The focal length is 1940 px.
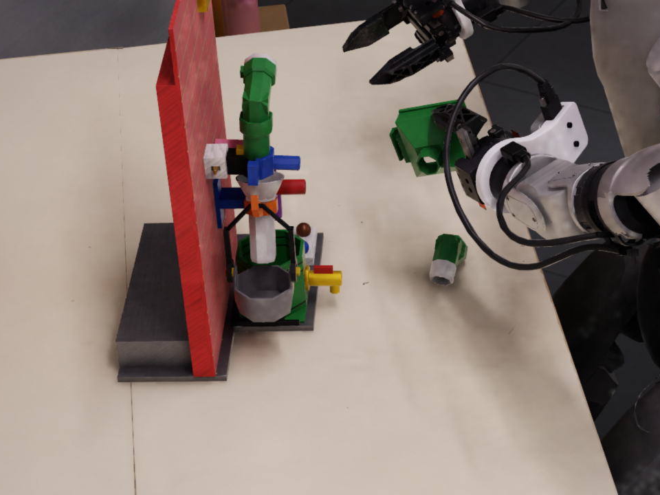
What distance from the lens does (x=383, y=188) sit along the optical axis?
78.91 inches

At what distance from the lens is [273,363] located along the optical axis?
5.829 feet

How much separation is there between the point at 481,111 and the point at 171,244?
42.3 cm

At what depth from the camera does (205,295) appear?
1706 millimetres

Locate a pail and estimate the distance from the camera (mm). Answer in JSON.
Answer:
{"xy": [267, 291], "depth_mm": 1779}

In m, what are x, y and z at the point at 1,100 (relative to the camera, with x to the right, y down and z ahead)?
(-0.372, -0.166, 2.200)

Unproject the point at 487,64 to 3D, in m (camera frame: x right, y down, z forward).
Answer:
(0.304, -0.352, 3.742)

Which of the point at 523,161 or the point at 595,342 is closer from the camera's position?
the point at 523,161

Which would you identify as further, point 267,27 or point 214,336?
point 267,27

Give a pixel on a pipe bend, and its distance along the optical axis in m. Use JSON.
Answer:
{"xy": [253, 95], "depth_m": 1.675}

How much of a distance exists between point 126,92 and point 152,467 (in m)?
0.646

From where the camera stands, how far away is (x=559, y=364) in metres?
1.750

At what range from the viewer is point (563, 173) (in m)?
1.574

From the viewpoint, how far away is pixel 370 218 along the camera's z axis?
195.9cm

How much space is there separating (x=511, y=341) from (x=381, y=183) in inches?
11.75

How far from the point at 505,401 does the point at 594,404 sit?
0.378m

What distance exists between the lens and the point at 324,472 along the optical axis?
5.412 feet

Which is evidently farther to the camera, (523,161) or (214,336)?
(214,336)

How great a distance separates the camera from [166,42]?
2.924 meters

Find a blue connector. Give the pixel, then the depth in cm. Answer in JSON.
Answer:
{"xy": [261, 169], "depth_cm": 170.4}
